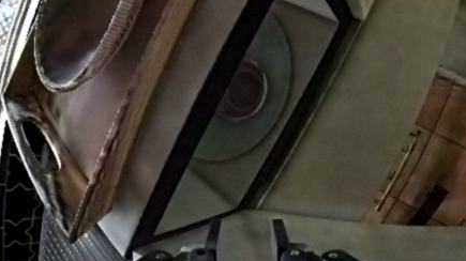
Q: Which way and how far, on each of its three axes, should the hand travel to reach the surface at (19, 129) in mm?
A: left 353 mm, then up 20 mm, then forward 187 mm
Q: Which way and how far, on each of its three axes, should the hand travel to reach the surface at (75, 102) in mm?
A: left 244 mm, then up 63 mm, then forward 198 mm
